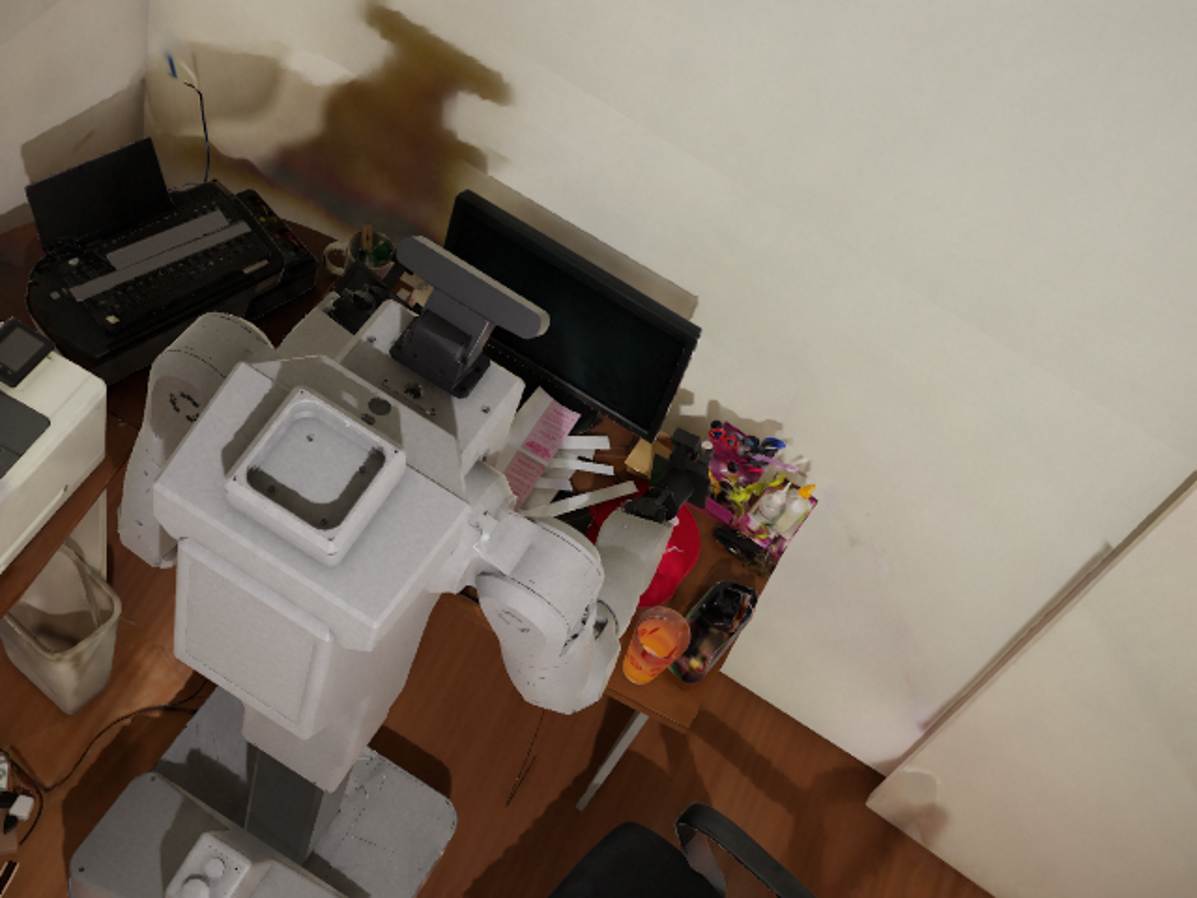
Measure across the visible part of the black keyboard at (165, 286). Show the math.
Physical size ≈ 30.4 cm
Edge pixels: (93, 317), (265, 246)
Apparent size = √((265 - 93)² + (317 - 246)²) = 186 px
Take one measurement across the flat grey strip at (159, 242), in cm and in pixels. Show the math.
Physical size ≈ 20.3 cm
Edge pixels: (110, 263), (224, 217)
Apparent size = √((224 - 110)² + (263 - 217)²) = 123 px
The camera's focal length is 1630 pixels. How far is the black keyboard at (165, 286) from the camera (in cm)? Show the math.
Depth = focal length × physical size / apparent size = 1630 × 30.4 / 186 = 266.4 cm
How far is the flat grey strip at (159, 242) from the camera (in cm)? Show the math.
Depth = focal length × physical size / apparent size = 1630 × 20.3 / 123 = 269.0 cm
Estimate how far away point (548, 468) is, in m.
2.708
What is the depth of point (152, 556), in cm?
212.3
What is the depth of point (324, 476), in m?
1.573
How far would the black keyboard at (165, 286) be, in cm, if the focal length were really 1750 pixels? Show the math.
Depth = focal length × physical size / apparent size = 1750 × 30.4 / 186 = 286.0 cm
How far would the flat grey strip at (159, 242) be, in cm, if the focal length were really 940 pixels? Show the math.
Depth = focal length × physical size / apparent size = 940 × 20.3 / 123 = 155.1 cm
